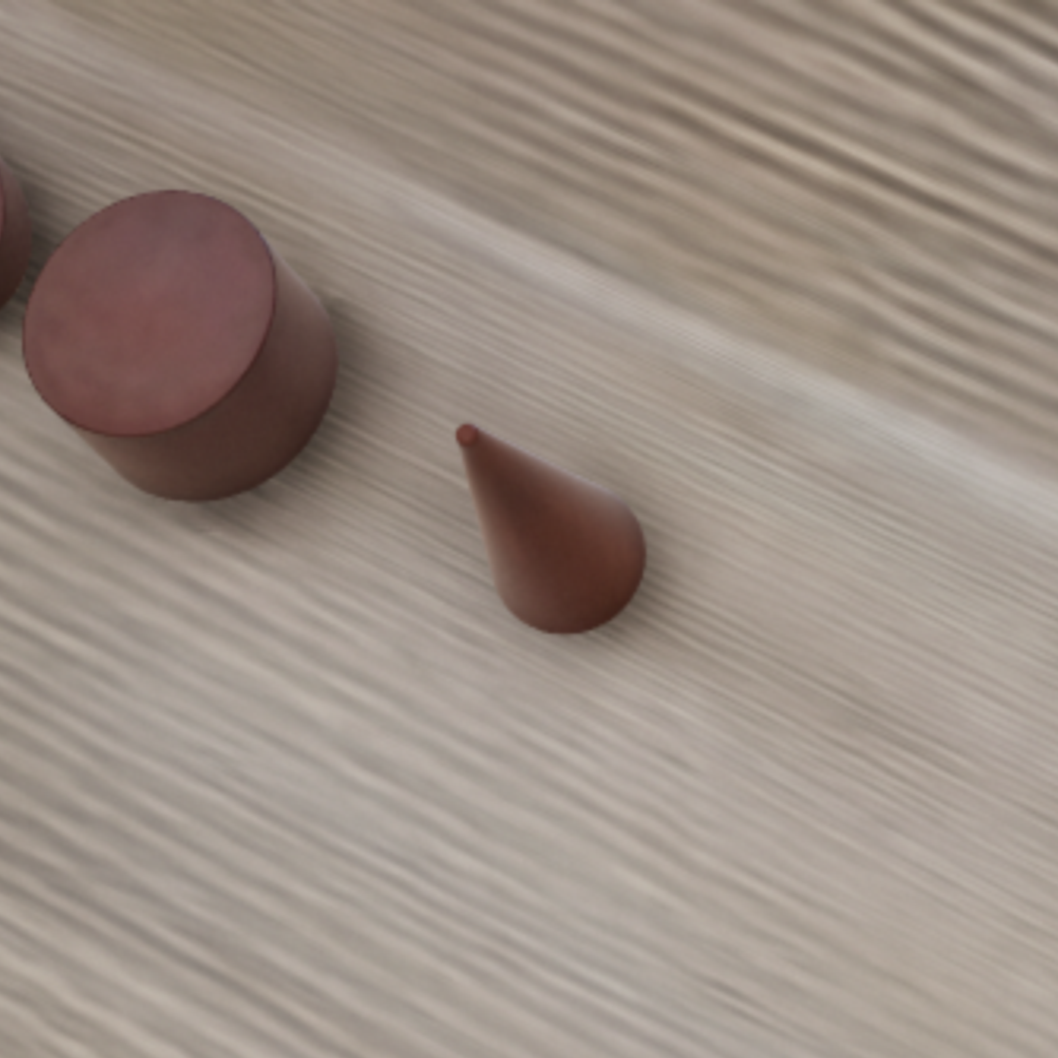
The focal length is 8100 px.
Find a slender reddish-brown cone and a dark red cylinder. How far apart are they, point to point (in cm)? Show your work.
Slender reddish-brown cone: at (584, 581), depth ≈ 121.8 cm
Dark red cylinder: at (242, 384), depth ≈ 121.2 cm
Offset across the image ≈ 5.9 cm
Depth offset = 121.8 − 121.2 = 0.6 cm
Straight-line distance = √(offset across the image² + depth offset²) = √(5.9² + 0.6²) = 5.9 cm
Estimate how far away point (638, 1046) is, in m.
1.216
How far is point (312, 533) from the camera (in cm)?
124.5
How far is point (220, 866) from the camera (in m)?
1.236
